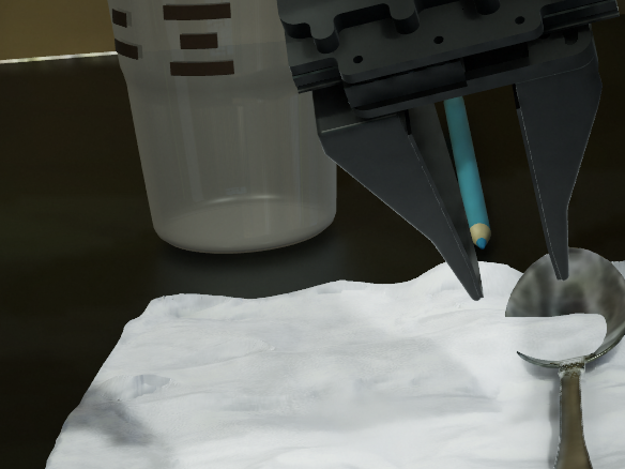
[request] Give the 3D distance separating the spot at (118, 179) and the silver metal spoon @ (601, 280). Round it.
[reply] The distance is about 26 cm.
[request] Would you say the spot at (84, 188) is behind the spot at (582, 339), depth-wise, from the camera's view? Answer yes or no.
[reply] yes
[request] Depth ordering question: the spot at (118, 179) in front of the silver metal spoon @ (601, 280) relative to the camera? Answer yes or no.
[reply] no
